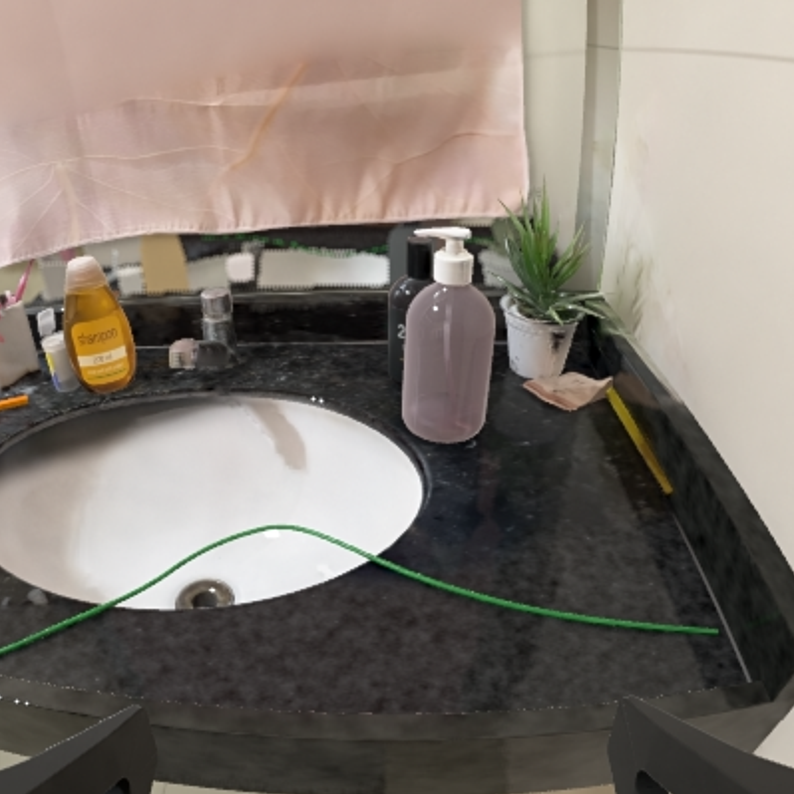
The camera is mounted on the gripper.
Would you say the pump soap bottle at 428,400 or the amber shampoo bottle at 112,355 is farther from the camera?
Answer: The amber shampoo bottle.
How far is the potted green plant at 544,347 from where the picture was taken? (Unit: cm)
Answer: 58.0 cm.
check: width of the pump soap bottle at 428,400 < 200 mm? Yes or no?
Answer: Yes.
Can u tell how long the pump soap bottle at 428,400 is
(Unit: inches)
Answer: 5.1 in.
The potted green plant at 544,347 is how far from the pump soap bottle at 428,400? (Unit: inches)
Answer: 6.2 in.
